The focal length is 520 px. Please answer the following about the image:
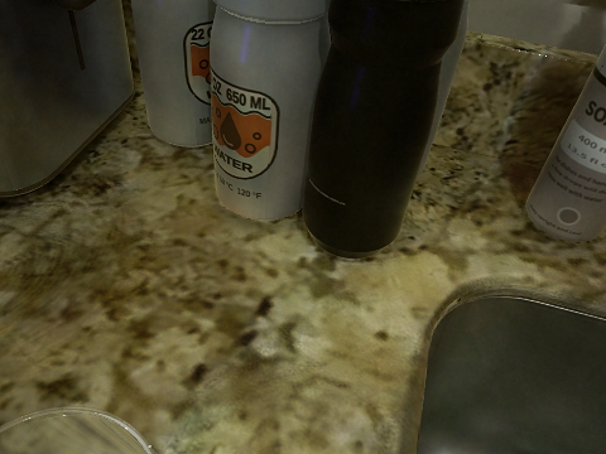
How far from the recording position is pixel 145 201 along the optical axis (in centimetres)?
39.4

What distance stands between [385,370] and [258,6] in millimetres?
215

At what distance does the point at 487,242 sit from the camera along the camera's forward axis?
39.4 cm

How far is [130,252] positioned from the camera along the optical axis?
0.355 m

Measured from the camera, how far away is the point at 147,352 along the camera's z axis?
11.83 inches

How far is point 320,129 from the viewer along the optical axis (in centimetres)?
30.8

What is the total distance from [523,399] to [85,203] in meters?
0.394

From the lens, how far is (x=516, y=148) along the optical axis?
46.4cm

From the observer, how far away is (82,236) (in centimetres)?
36.2

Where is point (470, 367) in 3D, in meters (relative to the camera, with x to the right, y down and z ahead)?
(0.140, 0.118, 0.441)

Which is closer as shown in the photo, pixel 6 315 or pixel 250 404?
pixel 250 404

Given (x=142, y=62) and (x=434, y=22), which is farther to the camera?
(x=142, y=62)

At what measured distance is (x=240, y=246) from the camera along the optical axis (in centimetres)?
36.8

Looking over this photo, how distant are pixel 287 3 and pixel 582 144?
0.220 meters

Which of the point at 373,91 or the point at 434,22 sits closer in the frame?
the point at 434,22

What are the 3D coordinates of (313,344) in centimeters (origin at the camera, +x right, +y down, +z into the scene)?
(0.6, 7.1, 31.5)

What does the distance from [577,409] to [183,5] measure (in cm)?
44.4
